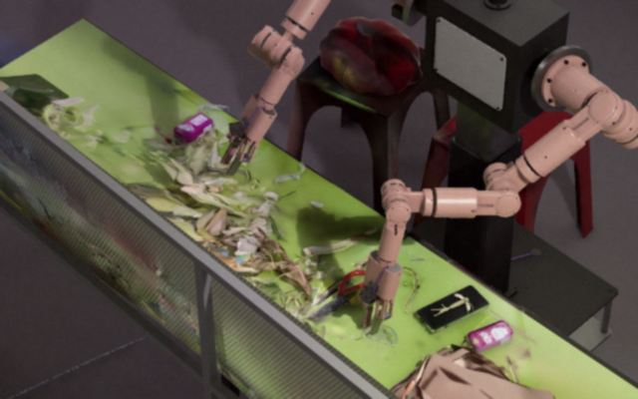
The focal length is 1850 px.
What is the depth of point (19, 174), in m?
4.523
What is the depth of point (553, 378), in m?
4.222
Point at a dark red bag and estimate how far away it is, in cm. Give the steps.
Pixel: (361, 65)
Edges: (335, 25), (405, 87)
Size in pixels = sqrt((405 - 335)^2 + (87 - 25)^2) = 94 px
True size ≈ 28.2 cm
Distance = focal length * true size / size in pixels = 1850 * 28.2 / 94 = 555.0 cm
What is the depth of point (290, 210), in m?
4.614
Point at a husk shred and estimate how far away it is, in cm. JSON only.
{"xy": [196, 163], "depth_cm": 472.6}
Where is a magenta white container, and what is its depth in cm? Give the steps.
Pixel: (494, 339)
Edges: (463, 347), (510, 328)
Size in pixels = sqrt((510 - 463)^2 + (347 - 328)^2) = 51 px
True size ≈ 11.8 cm
Distance = focal length * true size / size in pixels = 1850 * 11.8 / 51 = 428.0 cm
